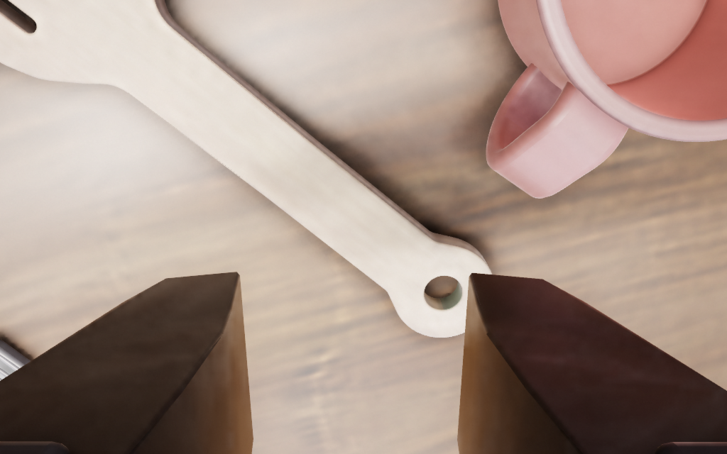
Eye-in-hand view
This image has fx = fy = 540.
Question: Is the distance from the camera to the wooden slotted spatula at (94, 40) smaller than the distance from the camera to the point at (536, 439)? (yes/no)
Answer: no

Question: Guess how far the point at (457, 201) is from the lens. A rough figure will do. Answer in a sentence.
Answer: The scene depth at the point at (457, 201) is 5 inches.

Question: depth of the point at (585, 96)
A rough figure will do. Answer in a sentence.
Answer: Measured from the camera, the point at (585, 96) is 3 inches away.

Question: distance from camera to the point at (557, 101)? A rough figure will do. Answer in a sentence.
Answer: The depth of the point at (557, 101) is 3 inches.

